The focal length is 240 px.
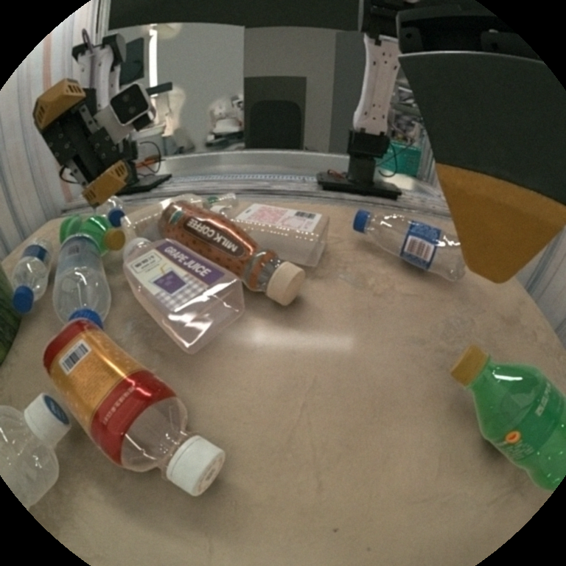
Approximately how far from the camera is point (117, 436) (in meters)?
0.070

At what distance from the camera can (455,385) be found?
14.4 cm

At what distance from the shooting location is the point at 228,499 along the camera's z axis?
91 mm

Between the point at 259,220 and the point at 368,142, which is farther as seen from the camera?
the point at 368,142

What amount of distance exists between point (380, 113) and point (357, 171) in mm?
147

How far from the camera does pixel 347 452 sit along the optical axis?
0.115 metres

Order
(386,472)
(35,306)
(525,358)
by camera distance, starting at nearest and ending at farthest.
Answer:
(386,472) < (525,358) < (35,306)

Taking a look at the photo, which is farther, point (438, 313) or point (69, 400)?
point (438, 313)

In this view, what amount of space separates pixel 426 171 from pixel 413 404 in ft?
2.683

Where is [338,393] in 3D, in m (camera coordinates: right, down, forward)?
(0.039, 0.077, 0.148)

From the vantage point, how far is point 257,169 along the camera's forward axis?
2.044 feet

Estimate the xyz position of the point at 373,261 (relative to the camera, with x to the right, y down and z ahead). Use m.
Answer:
(0.110, -0.026, 0.272)

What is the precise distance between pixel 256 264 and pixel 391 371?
0.458ft

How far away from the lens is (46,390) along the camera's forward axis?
0.117 meters

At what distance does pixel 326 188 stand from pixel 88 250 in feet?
1.501

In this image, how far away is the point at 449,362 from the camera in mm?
161

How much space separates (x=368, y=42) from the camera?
197 millimetres

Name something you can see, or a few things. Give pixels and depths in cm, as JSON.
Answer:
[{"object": "clear plastic bottle", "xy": [79, 267], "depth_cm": 15.7}, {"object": "green plastic bottle", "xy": [512, 396], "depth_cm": 8.3}]
